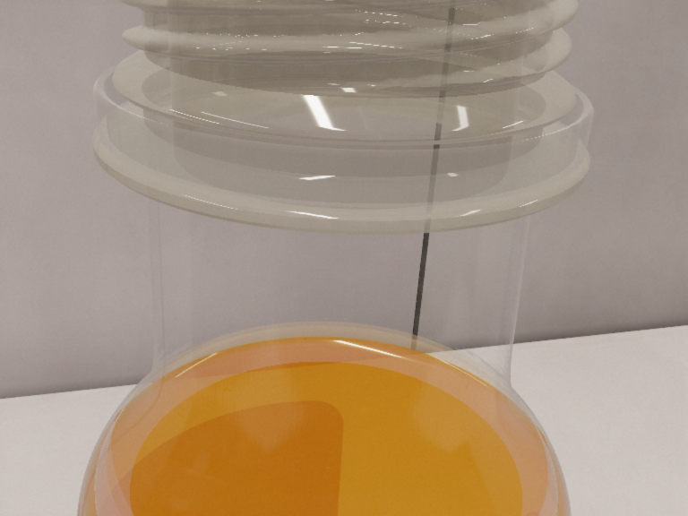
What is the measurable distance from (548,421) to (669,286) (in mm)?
115

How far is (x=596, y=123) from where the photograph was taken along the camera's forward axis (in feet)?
1.078

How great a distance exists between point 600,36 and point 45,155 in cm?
22.2

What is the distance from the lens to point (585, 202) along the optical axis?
0.344 meters

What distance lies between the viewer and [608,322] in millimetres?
378

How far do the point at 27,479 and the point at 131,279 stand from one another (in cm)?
8.2

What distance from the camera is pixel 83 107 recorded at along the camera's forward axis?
270 millimetres

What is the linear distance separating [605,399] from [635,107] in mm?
127

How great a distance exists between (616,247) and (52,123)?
0.252 meters

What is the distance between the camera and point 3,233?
281mm

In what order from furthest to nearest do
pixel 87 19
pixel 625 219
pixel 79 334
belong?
pixel 625 219 > pixel 79 334 > pixel 87 19

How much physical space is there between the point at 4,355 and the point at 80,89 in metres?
0.112

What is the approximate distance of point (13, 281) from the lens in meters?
0.290

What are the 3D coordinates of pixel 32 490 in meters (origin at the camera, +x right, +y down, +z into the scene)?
(-0.107, 0.080, 0.262)

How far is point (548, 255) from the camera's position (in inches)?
13.86

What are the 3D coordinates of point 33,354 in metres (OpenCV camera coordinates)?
(-0.124, 0.038, 0.305)

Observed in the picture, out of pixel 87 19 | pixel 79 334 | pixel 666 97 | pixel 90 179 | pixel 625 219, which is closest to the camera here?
pixel 87 19

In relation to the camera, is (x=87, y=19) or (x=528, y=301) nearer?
(x=87, y=19)

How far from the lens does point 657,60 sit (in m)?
0.323

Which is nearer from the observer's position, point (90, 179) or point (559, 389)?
point (90, 179)

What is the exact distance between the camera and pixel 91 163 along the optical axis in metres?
0.279

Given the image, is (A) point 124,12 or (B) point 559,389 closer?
(A) point 124,12

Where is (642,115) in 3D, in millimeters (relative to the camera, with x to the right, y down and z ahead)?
(130, -62, 333)
